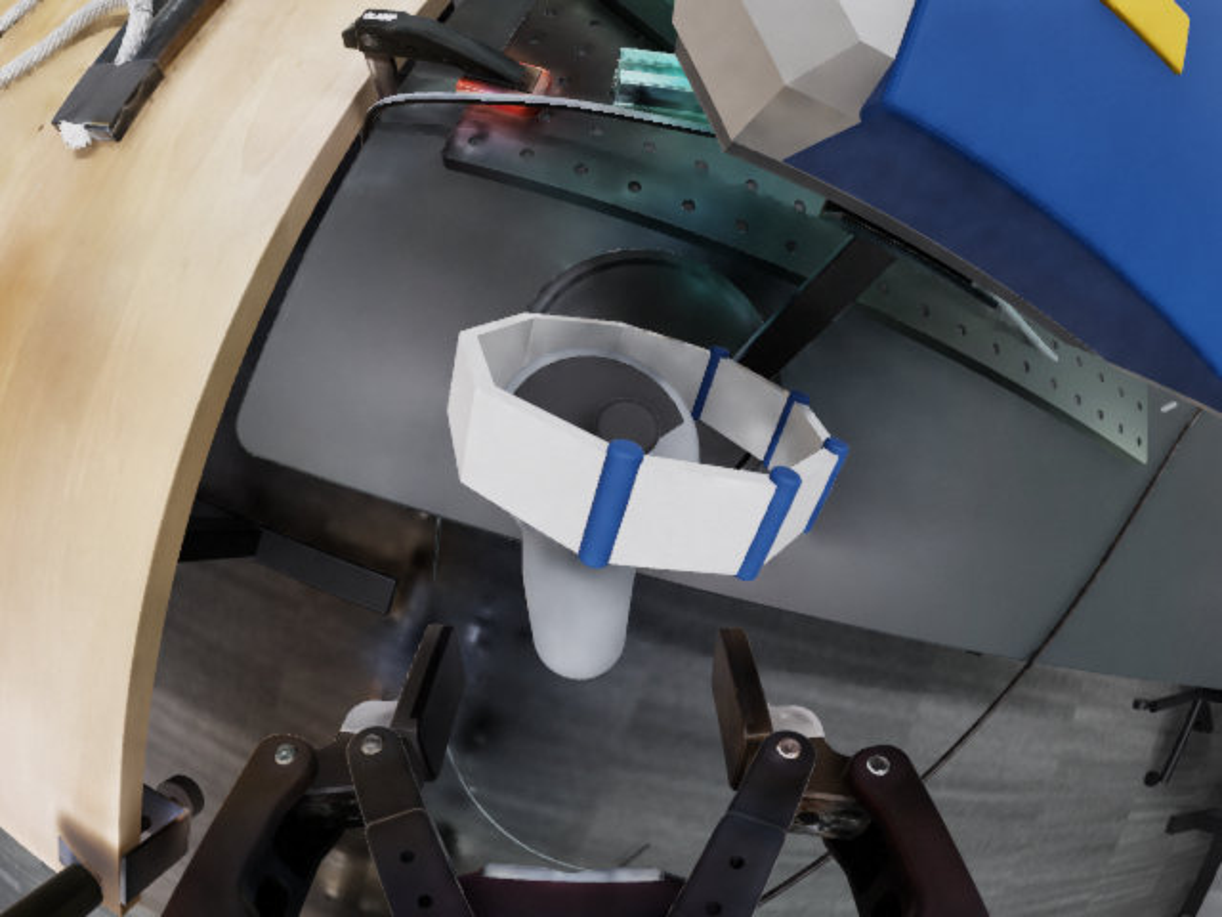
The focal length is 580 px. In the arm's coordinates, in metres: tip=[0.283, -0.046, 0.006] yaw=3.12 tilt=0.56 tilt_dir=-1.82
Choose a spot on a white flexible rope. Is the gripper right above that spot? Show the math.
White flexible rope: at (136, 12)
Where the gripper would land: (584, 627)
Offset right in the image: about -0.291 m
Offset up in the image: about 0.333 m
Image right, in the arm's axes = (cos(yaw), sin(yaw)) = (cos(3.12), sin(3.12)) = (-1.000, 0.022)
Image up, in the arm's axes = (-sin(yaw), cos(yaw)) = (-0.022, -1.000)
Move = offset right * image right + offset up * image up = -0.291 * (-1.000, 0.022) + 0.333 * (-0.022, -1.000) = (0.284, -0.339) m
New position = tip + move = (0.283, -0.046) + (0.284, -0.339) = (0.567, -0.385) m
Length of the move = sqrt(0.284^2 + (-0.339)^2) = 0.442 m
Lined up (within 0.02 m)? 0.442 >= 0.02, so no
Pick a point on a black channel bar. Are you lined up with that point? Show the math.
Black channel bar: at (121, 94)
Where the gripper would land: (584, 627)
Offset right in the image: about -0.280 m
Offset up in the image: about 0.268 m
Image right, in the arm's axes = (cos(yaw), sin(yaw)) = (cos(3.12), sin(3.12)) = (-1.000, 0.022)
Image up, in the arm's axes = (-sin(yaw), cos(yaw)) = (-0.022, -1.000)
Move = offset right * image right + offset up * image up = -0.280 * (-1.000, 0.022) + 0.268 * (-0.022, -1.000) = (0.274, -0.274) m
New position = tip + move = (0.283, -0.046) + (0.274, -0.274) = (0.557, -0.320) m
Length of the move = sqrt(0.274^2 + (-0.274)^2) = 0.387 m
Lined up (within 0.02 m)? 0.387 >= 0.02, so no
